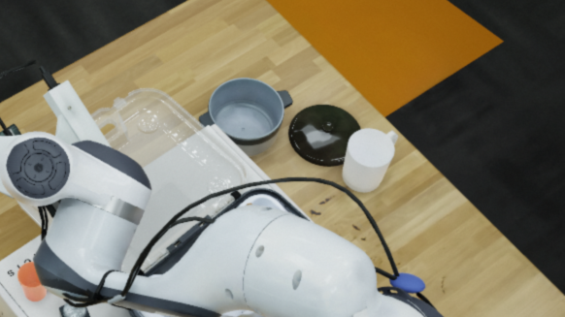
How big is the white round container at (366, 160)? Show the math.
Real size ~ 10.5 cm
Opposite edges: (362, 191), (375, 128)
Size in the image = sqrt((375 - 362)**2 + (191 - 128)**2) = 64 px
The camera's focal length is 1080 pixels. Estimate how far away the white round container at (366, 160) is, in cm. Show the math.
Distance from the camera = focal length * real size / size in the image = 1080 * 10.5 / 64 = 177.2 cm
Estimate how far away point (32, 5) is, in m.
2.866
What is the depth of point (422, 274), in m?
1.673
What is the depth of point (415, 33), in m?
2.880
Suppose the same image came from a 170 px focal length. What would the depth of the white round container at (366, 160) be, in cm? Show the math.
Distance from the camera = focal length * real size / size in the image = 170 * 10.5 / 64 = 27.9 cm
